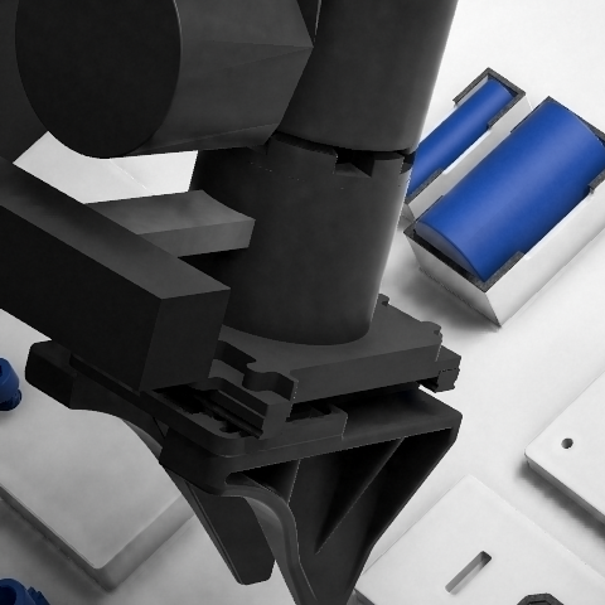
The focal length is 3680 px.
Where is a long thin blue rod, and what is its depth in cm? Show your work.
Location: (485, 103)
Opposite edges: (439, 124), (465, 152)
Span in pixels = sqrt((465 - 439)^2 + (152 - 124)^2) = 38 px
Real span ≈ 1.2 cm
Distance from the camera = focal length * real span / span in pixels = 3680 * 1.2 / 38 = 116.2 cm
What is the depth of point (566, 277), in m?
1.16
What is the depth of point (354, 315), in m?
0.98
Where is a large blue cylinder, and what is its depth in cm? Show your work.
Location: (552, 185)
Opposite edges: (450, 257), (588, 128)
Span in pixels = sqrt((588 - 450)^2 + (257 - 128)^2) = 189 px
Real span ≈ 6.0 cm
Distance from the camera = focal length * real span / span in pixels = 3680 * 6.0 / 189 = 116.8 cm
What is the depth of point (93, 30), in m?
0.90
